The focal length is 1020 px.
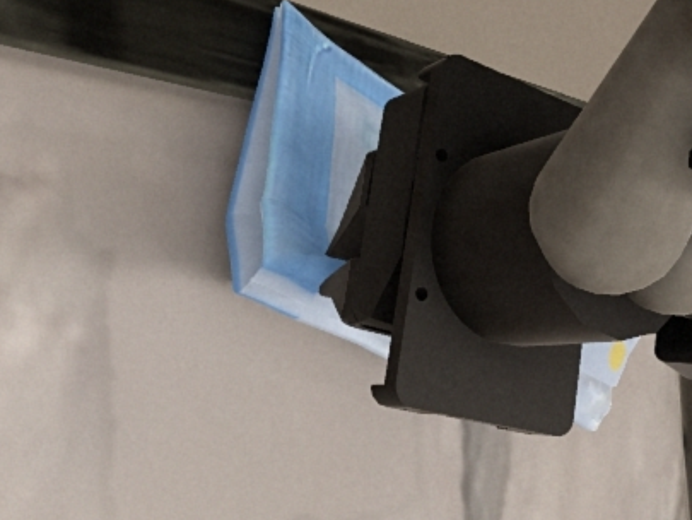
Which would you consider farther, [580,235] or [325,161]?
[325,161]

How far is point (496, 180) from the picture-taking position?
0.263 m

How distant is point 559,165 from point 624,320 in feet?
0.159

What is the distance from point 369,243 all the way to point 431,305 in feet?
0.104

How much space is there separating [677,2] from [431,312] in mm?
113

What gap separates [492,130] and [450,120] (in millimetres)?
15

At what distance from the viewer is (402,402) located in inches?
10.65

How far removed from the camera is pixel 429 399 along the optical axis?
275 millimetres

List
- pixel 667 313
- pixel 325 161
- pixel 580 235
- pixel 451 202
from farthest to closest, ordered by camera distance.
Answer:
pixel 325 161
pixel 451 202
pixel 667 313
pixel 580 235

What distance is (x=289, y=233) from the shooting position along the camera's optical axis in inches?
14.68

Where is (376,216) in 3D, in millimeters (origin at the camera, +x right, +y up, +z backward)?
(9, 13, -300)

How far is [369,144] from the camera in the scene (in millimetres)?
436

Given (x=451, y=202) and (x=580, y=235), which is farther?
(x=451, y=202)

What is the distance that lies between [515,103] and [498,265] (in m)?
0.066

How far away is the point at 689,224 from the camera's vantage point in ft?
0.745

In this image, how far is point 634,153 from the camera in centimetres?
21.2

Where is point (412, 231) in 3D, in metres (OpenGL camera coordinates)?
(0.019, 0.008, -0.281)

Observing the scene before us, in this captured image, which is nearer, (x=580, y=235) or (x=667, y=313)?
(x=580, y=235)

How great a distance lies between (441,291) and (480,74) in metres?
0.066

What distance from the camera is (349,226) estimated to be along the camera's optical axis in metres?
0.328

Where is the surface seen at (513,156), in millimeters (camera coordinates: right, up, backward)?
(44, 27, -265)

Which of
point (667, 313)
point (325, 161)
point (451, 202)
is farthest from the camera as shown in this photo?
point (325, 161)

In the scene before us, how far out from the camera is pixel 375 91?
1.482ft
